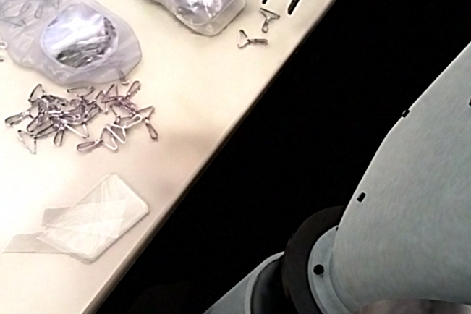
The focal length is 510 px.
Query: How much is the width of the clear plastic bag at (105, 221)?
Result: 7.9 cm
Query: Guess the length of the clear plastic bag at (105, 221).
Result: 13.1 cm
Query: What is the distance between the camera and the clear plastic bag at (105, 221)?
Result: 76.2 cm
